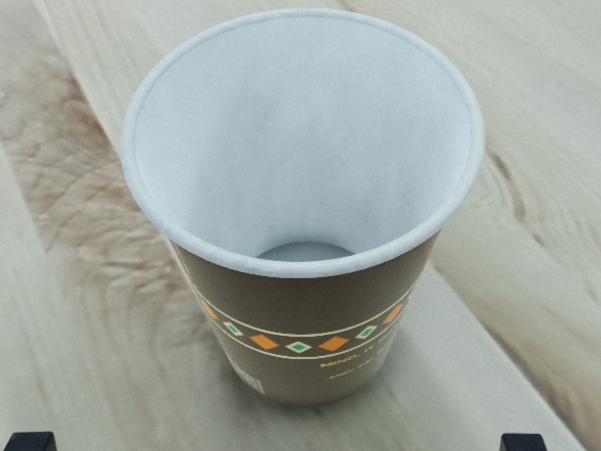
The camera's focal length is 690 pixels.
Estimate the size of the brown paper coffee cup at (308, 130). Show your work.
Real size: about 9.5 cm
Endpoints: (210, 322), (368, 15)
Size in the image = sqrt((368 - 210)^2 + (322 - 15)^2) = 345 px
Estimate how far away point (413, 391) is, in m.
0.236
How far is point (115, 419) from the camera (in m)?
0.231
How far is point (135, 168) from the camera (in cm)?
16.0
